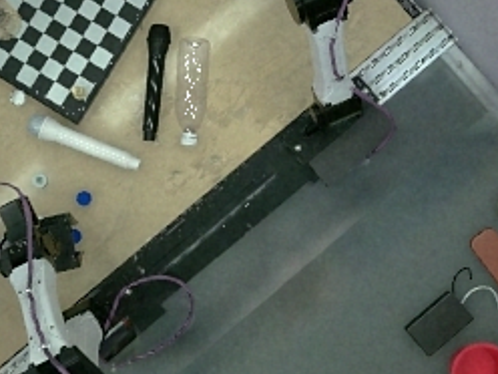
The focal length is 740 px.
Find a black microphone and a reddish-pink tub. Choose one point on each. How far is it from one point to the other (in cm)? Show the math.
Black microphone: at (157, 59), depth ~ 146.1 cm
Reddish-pink tub: at (470, 368), depth ~ 144.1 cm
Difference in the image plane ~ 85.8 cm
Depth difference = 146.1 - 144.1 = 2.0 cm
Distance = sqrt(difference in the image plane**2 + depth difference**2) = sqrt(85.8**2 + 2.0**2) = 85.8 cm
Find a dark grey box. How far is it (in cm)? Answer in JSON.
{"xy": [428, 332], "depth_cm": 142.7}
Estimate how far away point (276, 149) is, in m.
1.48
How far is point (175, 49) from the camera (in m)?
1.50
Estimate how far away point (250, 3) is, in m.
1.50
